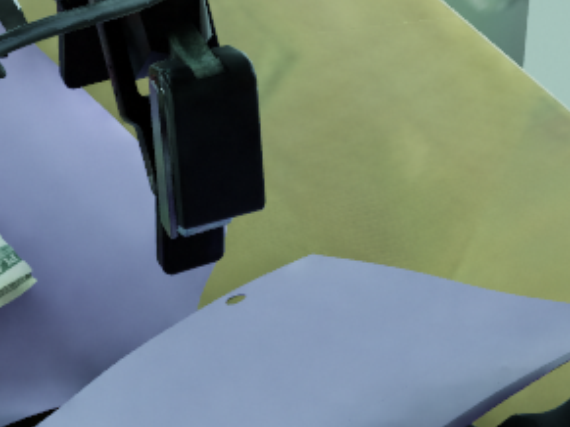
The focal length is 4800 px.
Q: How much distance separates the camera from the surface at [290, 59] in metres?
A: 1.83 m
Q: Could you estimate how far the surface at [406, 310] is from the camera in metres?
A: 1.63 m
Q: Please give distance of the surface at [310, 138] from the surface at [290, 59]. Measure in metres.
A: 0.05 m
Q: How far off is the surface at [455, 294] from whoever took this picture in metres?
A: 1.63 m
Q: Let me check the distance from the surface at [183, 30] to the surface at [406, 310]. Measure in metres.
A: 0.20 m
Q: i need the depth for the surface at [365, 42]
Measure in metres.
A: 1.84 m
